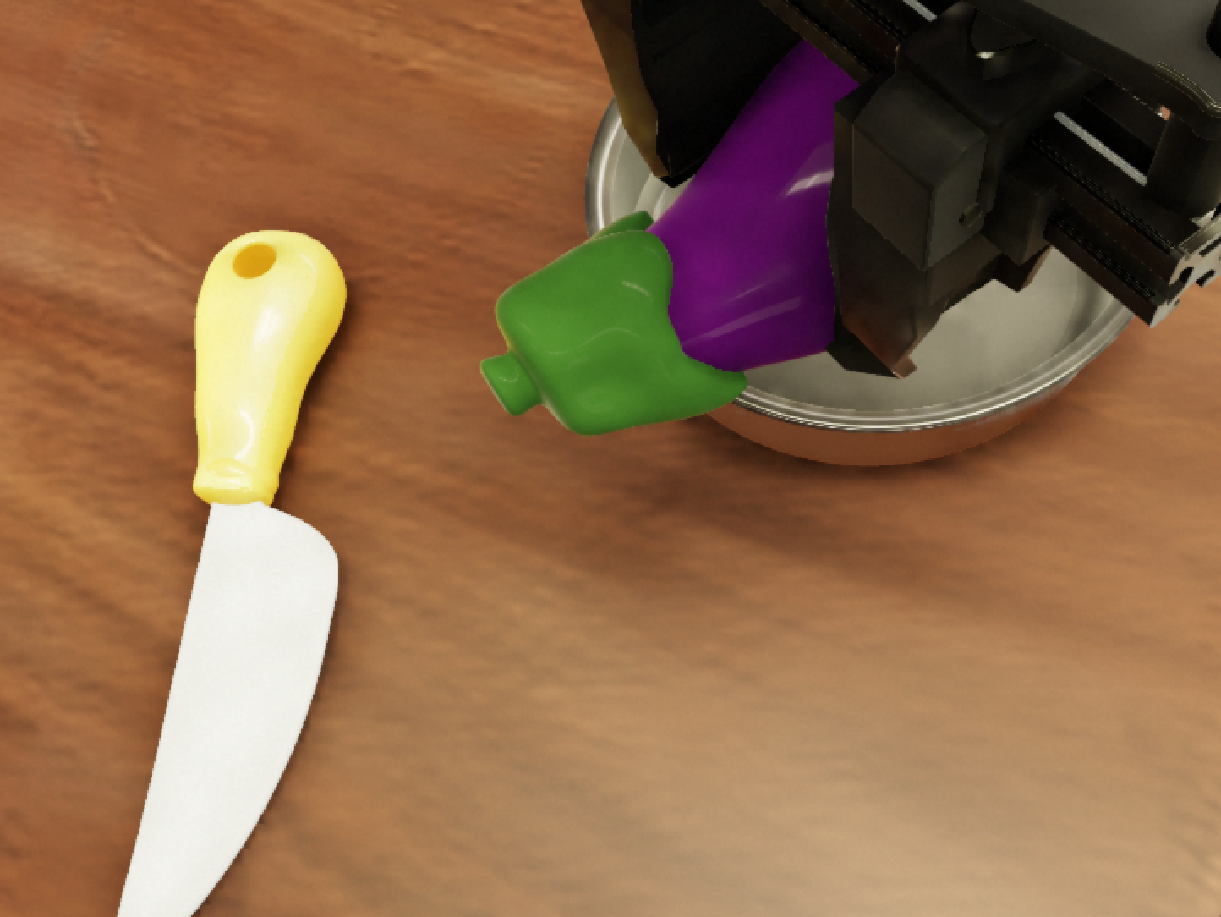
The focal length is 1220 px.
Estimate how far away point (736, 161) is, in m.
0.15
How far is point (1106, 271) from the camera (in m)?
0.11
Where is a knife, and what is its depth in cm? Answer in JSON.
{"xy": [247, 391], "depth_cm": 22.0}
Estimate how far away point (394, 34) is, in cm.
27.3
